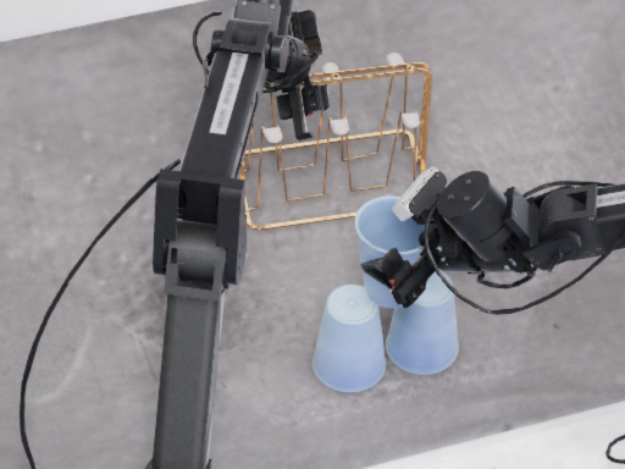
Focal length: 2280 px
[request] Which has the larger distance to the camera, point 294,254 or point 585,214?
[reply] point 294,254
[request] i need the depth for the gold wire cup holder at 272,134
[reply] ~8.7 ft
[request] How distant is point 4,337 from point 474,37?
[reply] ~2.5 ft
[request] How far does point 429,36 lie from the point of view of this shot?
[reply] ~9.8 ft
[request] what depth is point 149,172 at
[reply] ~9.2 ft
